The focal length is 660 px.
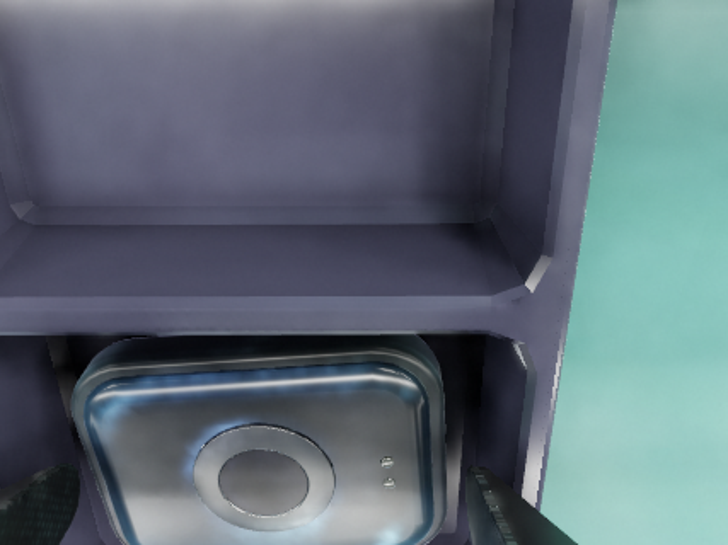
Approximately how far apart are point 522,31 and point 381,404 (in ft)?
0.159

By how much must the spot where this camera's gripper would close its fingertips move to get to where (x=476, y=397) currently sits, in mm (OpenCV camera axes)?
(30, -10, 7)

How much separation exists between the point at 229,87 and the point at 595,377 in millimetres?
90

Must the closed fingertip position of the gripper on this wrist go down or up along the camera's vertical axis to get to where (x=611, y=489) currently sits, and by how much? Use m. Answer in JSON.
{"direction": "down", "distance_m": 0.018}

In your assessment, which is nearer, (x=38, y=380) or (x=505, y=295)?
(x=505, y=295)

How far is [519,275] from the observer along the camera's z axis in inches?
2.87

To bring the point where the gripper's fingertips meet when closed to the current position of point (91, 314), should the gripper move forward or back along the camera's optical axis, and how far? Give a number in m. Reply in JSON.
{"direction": "back", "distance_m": 0.019}

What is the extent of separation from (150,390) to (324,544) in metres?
0.036

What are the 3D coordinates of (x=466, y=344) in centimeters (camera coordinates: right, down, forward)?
(1.5, 1.1, 9.5)

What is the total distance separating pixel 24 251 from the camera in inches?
3.18

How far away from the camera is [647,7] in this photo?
0.321 ft

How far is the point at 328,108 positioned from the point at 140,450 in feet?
0.173

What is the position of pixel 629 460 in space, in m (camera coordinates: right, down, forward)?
(0.056, 0.040, 0.138)

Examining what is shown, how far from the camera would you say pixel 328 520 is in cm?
9.6

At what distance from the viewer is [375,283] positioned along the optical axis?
0.244ft

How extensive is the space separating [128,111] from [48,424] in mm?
48

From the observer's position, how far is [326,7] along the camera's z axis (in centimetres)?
7.5

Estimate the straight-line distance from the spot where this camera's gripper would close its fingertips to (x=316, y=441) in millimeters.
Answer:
9

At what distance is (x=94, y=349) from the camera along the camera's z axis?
0.317 feet

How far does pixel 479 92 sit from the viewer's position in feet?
0.259

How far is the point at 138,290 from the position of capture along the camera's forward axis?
0.074 m

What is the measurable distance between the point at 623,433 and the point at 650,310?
2.9 cm

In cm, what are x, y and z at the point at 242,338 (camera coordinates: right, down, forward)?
(-1.6, 0.9, 8.9)
